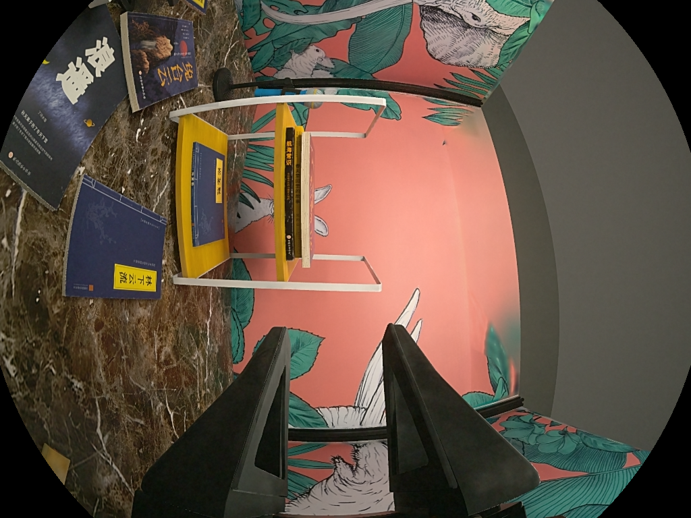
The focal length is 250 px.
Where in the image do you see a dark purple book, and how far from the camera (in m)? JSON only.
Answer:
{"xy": [169, 49], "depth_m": 0.217}

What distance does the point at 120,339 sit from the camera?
0.217m

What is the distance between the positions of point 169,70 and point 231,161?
1.224 ft

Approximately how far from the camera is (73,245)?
0.474 feet

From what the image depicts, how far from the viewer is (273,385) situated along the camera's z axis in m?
0.068

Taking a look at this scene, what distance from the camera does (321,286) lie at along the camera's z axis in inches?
14.68

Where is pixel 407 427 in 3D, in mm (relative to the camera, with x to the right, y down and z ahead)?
(24, 64, 78)

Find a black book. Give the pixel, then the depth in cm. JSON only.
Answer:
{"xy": [289, 160], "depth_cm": 35.0}

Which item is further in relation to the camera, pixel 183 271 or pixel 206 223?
pixel 206 223

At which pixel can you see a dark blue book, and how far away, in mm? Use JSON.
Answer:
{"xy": [112, 253], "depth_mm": 208}

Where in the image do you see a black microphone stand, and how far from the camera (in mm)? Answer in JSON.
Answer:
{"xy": [220, 79], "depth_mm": 422}

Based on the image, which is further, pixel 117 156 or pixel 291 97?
pixel 291 97

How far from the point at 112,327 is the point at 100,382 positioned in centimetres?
7.2

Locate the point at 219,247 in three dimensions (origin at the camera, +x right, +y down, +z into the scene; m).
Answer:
(-0.272, -0.026, 0.491)

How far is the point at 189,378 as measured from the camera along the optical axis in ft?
1.239

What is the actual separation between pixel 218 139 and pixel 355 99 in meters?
0.312

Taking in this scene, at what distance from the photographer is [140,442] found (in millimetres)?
194

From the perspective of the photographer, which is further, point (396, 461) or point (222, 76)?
point (222, 76)

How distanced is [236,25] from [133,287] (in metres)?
0.726

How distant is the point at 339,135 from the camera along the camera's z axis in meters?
0.511

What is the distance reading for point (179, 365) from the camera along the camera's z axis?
35.2 cm
